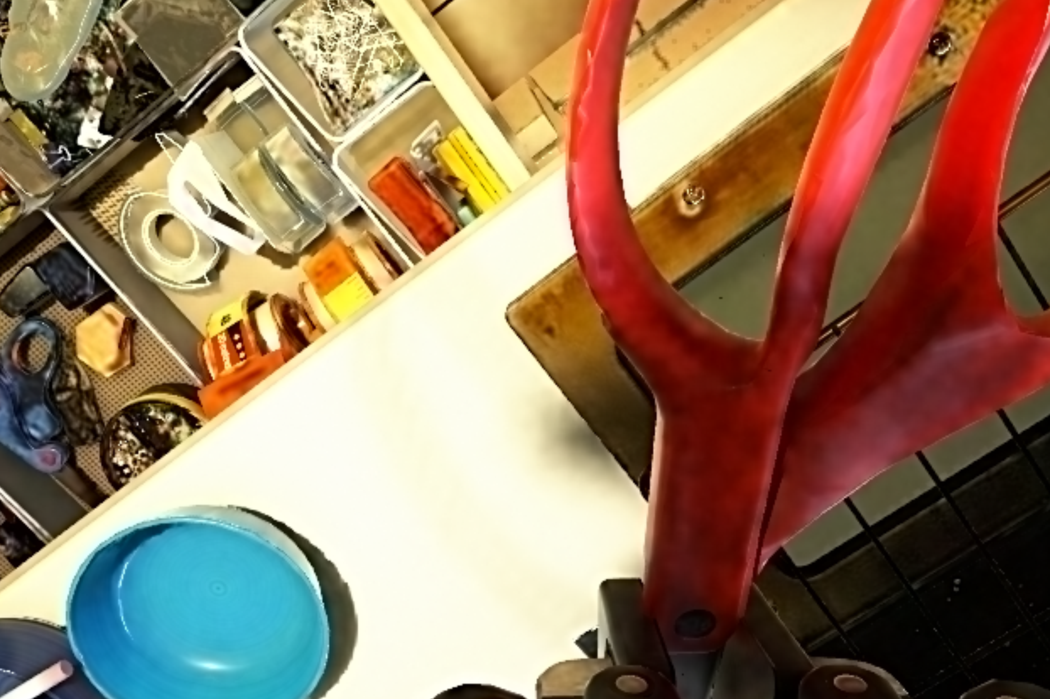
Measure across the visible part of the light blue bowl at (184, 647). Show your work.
Actual size ≈ 12.1 cm
Edge pixels: (79, 664), (318, 584)
Apparent size = √((318 - 79)² + (664 - 584)²) = 252 px
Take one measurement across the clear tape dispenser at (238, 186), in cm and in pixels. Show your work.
Actual size ≈ 8.2 cm
Edge pixels: (194, 138), (298, 253)
Apparent size = √((298 - 194)² + (253 - 138)²) = 155 px
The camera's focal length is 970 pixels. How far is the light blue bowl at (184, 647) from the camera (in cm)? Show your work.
Distance = focal length × actual size / apparent size = 970 × 12.1 / 252 = 46.6 cm
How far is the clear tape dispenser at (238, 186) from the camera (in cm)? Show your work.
Distance = focal length × actual size / apparent size = 970 × 8.2 / 155 = 51.3 cm
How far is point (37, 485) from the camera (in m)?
0.655
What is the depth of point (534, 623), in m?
0.491
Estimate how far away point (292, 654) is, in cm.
48.1
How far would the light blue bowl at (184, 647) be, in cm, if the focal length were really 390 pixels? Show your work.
Distance = focal length × actual size / apparent size = 390 × 12.1 / 252 = 18.7 cm
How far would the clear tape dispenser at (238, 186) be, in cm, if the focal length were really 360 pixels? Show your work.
Distance = focal length × actual size / apparent size = 360 × 8.2 / 155 = 19.0 cm
